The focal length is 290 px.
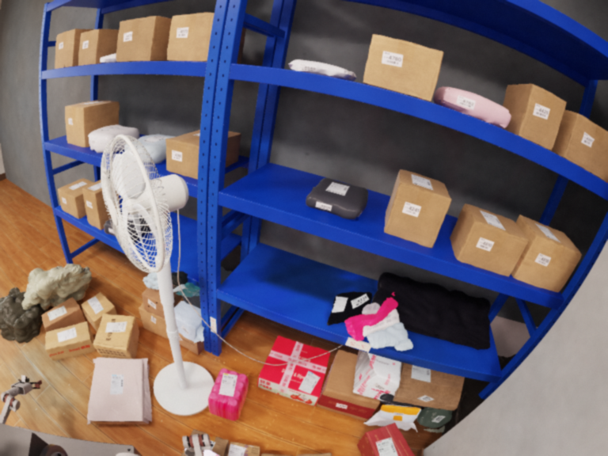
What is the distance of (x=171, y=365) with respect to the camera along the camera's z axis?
142.5cm

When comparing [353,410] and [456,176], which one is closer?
[456,176]

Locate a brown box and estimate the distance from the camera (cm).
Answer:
(351, 404), 132.2 cm

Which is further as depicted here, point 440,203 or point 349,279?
point 349,279

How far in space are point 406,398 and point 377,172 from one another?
1091 mm

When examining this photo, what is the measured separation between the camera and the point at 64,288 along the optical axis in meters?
1.382

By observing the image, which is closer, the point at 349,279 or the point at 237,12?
the point at 237,12

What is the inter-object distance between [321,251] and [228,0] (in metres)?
1.317

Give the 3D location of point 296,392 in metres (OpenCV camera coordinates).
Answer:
(-0.040, 0.868, 1.388)

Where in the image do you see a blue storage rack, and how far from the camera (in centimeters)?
[265,283], 144.0 centimeters

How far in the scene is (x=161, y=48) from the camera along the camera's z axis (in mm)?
967

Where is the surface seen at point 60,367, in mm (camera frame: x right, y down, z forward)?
(-1437, 825, 1173)

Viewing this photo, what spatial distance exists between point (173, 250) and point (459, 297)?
1598mm

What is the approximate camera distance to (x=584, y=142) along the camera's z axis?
2.131 feet

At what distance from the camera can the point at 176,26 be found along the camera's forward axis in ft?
2.866

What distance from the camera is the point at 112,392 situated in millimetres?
1137

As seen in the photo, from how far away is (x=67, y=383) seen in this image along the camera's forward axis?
111.3 cm

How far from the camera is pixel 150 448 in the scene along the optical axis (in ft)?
3.279

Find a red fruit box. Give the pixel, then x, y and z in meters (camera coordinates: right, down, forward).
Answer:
(301, 376), at (-0.015, 0.808, 1.461)

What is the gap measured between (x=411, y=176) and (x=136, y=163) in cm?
90.2
